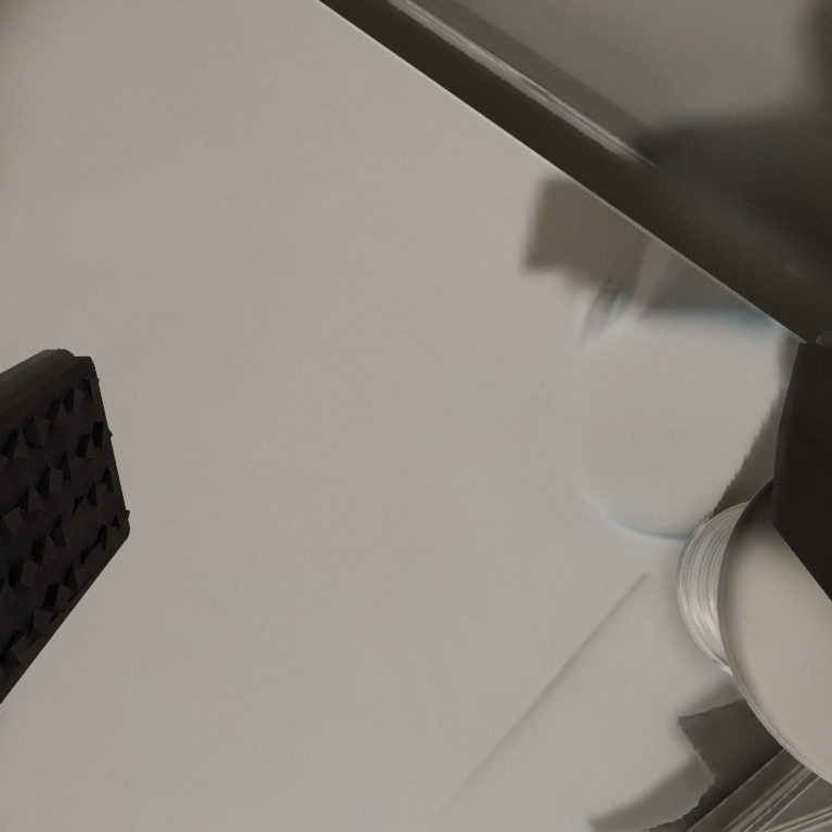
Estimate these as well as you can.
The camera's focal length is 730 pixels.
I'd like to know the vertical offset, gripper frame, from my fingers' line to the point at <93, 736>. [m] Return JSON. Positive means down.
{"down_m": 0.154}

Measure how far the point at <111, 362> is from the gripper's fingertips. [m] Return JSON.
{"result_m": 0.220}

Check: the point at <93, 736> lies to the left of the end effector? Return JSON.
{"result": true}

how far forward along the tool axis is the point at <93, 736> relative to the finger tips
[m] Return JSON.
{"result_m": 0.101}

